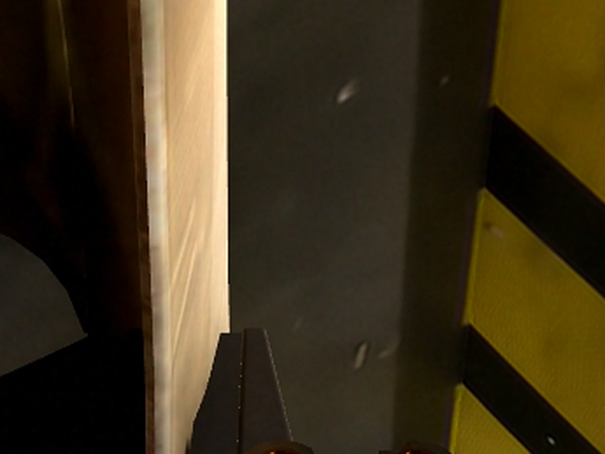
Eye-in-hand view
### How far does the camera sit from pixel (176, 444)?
approximately 0.16 meters

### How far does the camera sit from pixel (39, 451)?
approximately 0.16 meters

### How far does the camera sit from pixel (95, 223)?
approximately 0.49 meters

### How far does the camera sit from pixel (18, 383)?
approximately 0.55 meters

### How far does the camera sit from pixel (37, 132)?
approximately 0.54 meters

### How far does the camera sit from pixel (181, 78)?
approximately 0.12 meters

